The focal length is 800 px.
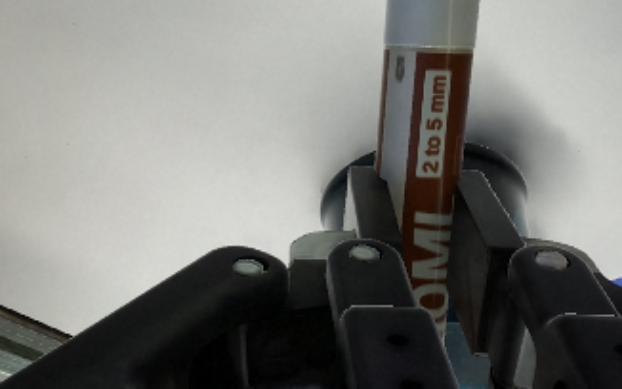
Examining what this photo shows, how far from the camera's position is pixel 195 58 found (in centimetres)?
33.5

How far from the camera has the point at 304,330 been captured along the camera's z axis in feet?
0.401

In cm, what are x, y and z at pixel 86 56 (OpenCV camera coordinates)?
(-9.4, -5.8, 33.2)

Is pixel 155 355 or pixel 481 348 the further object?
pixel 481 348

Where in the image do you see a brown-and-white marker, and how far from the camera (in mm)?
(426, 142), 157 mm

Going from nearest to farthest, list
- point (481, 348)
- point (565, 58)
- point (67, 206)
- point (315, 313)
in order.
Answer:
point (315, 313), point (481, 348), point (565, 58), point (67, 206)

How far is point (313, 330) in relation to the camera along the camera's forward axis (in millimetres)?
123

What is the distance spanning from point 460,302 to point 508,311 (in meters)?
0.025

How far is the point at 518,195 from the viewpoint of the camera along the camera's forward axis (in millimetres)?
389

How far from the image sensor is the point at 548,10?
31.9 centimetres

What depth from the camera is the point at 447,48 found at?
6.04 inches

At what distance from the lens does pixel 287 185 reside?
40.7cm

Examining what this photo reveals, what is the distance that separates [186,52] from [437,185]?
197 millimetres

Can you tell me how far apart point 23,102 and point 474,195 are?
0.843 feet

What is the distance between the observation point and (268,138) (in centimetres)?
37.7

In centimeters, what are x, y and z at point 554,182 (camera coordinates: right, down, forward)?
(12.0, -0.6, 40.8)

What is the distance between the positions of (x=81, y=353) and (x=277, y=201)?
32.0cm
